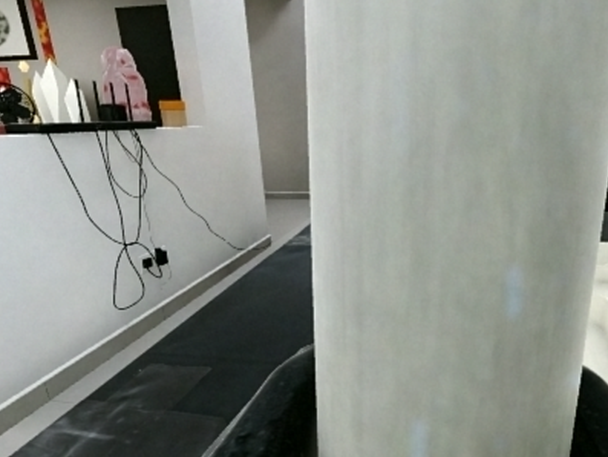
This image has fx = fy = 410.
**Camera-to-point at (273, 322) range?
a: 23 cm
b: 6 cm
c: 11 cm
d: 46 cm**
d

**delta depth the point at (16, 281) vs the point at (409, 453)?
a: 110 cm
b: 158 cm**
b

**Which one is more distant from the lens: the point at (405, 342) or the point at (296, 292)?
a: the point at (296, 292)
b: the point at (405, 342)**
a

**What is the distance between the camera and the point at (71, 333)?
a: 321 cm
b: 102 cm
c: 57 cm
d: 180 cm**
d

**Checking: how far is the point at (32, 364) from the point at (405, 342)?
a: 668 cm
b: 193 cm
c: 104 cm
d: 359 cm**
b

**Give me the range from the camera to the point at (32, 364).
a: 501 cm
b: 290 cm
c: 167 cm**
c

